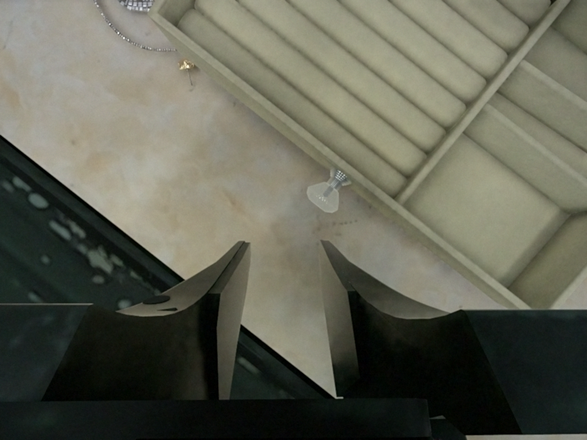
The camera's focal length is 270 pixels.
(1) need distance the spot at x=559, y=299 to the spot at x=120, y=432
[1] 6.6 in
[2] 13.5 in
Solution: 1
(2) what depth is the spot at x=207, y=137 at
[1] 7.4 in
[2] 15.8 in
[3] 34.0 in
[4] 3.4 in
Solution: 1
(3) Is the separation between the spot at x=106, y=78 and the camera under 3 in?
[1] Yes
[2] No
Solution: 2
